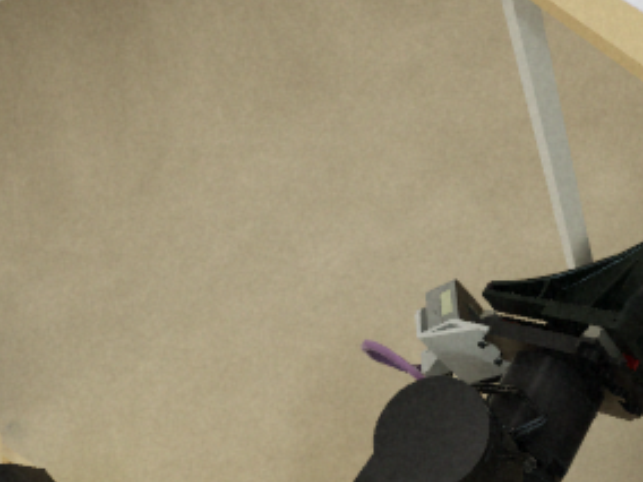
At what distance from the camera does the spot at pixel x=517, y=465 appear? Reply in plain English.
It's roughly 14.2 inches from the lens.
How far does the spot at pixel x=435, y=460 lie from the point of view of this shot? Reply in plain English.
That's 13.1 inches.
Using depth, how far is the spot at pixel x=571, y=437 from the spot at pixel x=451, y=315? Reply in plain English.
Just about 4.4 inches.
Find the depth of the spot at pixel x=392, y=446. Reply in plain English.
The camera is 13.7 inches from the spot at pixel x=392, y=446.
closer one? the spot at pixel x=571, y=437 / the spot at pixel x=3, y=460
Reply in plain English.
The spot at pixel x=571, y=437.
Camera-to-spot at pixel x=539, y=444 range? Reply in plain English.
I'd say 15.5 inches.
How far from the camera would you say the spot at pixel x=451, y=315 is? Reply in plain English.
The camera is 18.9 inches from the spot at pixel x=451, y=315.
